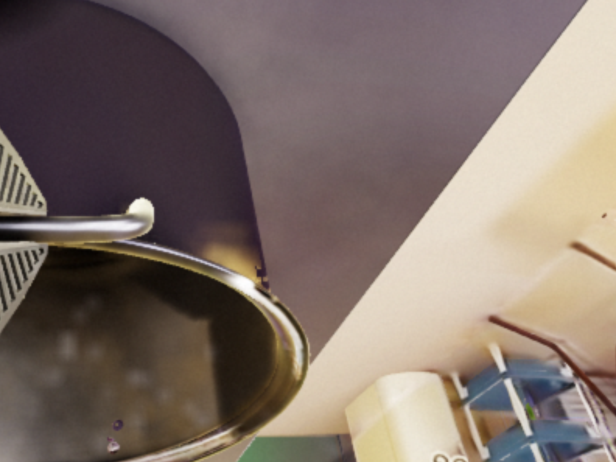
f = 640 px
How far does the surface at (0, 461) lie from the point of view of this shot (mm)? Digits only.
392
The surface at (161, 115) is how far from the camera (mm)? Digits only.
292
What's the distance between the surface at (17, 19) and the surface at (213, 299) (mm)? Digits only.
219
